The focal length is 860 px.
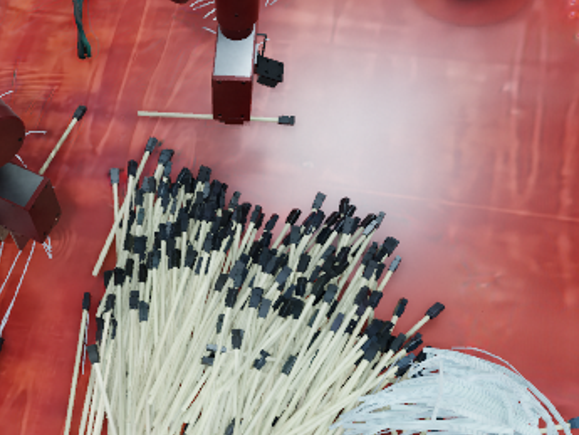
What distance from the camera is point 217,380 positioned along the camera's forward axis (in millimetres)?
877

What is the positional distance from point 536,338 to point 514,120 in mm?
287

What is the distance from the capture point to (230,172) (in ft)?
3.511

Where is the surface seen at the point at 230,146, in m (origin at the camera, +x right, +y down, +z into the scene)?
(-0.075, -0.087, 1.088)

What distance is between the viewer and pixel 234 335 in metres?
0.891

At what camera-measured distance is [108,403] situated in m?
0.894

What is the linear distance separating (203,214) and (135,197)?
0.340 feet

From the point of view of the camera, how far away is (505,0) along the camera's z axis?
1.218 meters

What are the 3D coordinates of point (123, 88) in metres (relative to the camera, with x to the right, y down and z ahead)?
(-0.217, -0.168, 1.122)

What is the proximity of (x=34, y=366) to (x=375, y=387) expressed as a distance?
0.376 meters

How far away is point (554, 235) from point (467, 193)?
10.8 cm

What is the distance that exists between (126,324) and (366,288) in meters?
0.264

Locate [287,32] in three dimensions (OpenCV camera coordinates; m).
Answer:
(-0.006, -0.242, 1.177)

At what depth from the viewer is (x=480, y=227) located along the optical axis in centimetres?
105.3

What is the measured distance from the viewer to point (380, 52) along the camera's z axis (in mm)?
1168

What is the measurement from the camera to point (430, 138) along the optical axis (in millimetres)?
1109

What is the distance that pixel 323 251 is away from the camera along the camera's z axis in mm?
964
